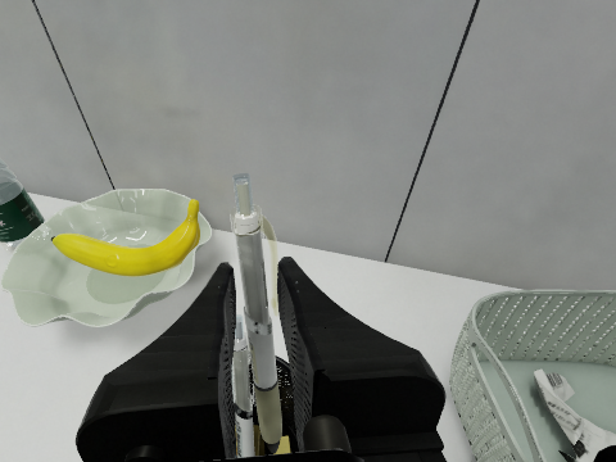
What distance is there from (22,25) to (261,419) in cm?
44.6

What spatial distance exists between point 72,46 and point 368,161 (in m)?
0.338

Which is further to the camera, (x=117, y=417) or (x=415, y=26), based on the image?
(x=415, y=26)

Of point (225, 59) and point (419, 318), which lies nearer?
point (225, 59)

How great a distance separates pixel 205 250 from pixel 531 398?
362 millimetres

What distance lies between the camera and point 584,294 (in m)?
0.265

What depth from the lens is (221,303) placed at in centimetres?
8.5

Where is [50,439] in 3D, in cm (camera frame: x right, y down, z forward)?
(-21.2, 17.2, 22.4)

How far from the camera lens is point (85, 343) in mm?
286

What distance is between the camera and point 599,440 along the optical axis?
252 mm

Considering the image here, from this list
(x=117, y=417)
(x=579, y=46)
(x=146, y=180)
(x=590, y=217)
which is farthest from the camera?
(x=146, y=180)

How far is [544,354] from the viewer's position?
310mm

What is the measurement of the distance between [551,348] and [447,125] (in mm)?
220

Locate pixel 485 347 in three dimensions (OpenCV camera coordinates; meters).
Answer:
(0.112, 0.075, 0.215)

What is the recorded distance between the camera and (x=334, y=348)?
62mm

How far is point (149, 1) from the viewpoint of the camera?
25.9cm

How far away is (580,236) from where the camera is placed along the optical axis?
0.333m
